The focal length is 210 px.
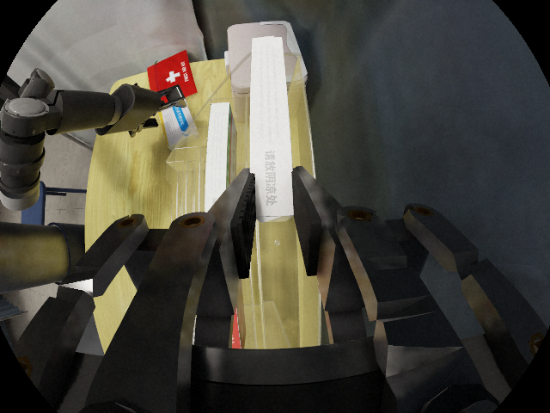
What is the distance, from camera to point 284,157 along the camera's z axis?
0.342ft

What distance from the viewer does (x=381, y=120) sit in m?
0.132

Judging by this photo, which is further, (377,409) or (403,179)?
(403,179)

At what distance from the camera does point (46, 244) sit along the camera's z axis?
10.54 inches

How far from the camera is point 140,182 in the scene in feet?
1.416

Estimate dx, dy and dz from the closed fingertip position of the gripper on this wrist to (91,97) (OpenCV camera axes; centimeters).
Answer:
(-20.5, -11.1, 2.9)

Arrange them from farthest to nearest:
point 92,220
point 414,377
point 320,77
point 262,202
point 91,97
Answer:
point 92,220
point 320,77
point 91,97
point 262,202
point 414,377

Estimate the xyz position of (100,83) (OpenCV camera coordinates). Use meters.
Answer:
(-0.713, -0.502, 0.524)

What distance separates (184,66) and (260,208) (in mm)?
609

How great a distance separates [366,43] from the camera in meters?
0.149

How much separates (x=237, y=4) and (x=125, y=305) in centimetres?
80.8

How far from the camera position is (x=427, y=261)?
0.080 meters

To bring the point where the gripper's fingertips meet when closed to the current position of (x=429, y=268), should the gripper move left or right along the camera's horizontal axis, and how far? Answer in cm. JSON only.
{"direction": "right", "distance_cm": 7.6}

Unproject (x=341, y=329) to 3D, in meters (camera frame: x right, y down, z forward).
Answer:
(0.017, 0.031, 0.045)

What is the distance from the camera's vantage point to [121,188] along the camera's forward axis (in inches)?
16.72

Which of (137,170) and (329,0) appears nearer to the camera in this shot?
(329,0)

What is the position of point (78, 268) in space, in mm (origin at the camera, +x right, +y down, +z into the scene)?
(-38, 12, 26)

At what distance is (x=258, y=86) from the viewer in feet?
0.358

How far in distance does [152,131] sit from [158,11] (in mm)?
354

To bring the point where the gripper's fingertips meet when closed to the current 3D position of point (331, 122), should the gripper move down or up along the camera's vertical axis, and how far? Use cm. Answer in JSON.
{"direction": "up", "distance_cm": 13.7}

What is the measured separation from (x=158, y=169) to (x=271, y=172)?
444 millimetres

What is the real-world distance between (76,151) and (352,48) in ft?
6.463

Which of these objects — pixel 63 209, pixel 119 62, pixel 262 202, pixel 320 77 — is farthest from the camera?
pixel 63 209

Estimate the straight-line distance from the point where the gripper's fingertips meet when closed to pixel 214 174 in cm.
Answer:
8.4

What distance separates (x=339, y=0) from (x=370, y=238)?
1.102 feet

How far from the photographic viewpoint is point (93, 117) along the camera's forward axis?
0.507ft

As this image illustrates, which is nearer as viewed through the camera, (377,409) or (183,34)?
(377,409)
